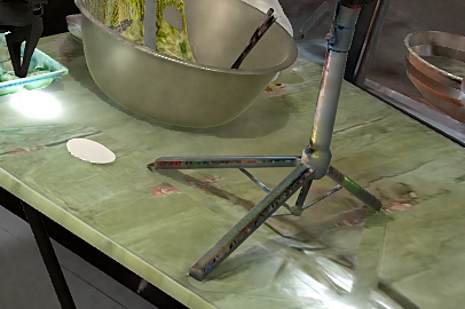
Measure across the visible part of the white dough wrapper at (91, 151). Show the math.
Real size ~ 6.6 cm
Edges: (66, 143), (114, 159)
Size in the image = sqrt((114 - 66)**2 + (159 - 143)**2) = 51 px
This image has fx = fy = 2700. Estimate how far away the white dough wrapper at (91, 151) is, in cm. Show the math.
Depth = focal length * real size / size in the image = 2700 * 6.6 / 51 = 349.4 cm
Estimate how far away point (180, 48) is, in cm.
384.4
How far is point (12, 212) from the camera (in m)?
4.471
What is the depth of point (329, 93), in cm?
335.3
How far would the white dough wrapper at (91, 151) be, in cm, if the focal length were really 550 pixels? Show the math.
Depth = focal length * real size / size in the image = 550 * 6.6 / 51 = 71.2 cm
